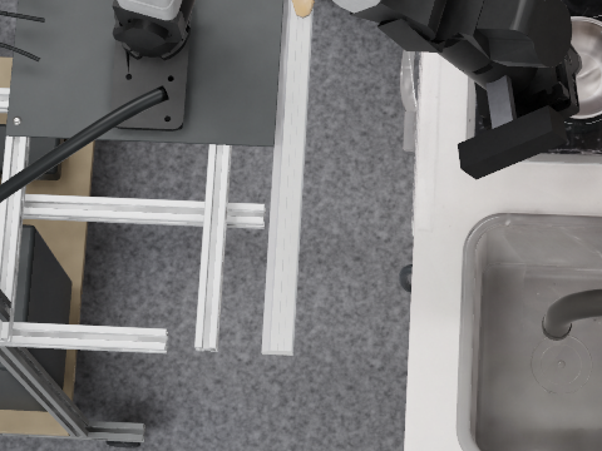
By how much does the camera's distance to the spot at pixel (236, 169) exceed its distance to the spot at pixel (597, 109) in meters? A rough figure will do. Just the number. 0.7
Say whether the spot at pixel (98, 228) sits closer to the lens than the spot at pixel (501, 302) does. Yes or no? no
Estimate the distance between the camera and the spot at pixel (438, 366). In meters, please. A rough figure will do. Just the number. 2.1
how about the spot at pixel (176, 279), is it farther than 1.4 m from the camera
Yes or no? yes
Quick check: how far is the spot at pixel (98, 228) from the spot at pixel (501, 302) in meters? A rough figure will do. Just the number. 0.8
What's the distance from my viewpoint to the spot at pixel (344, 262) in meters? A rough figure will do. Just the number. 2.8
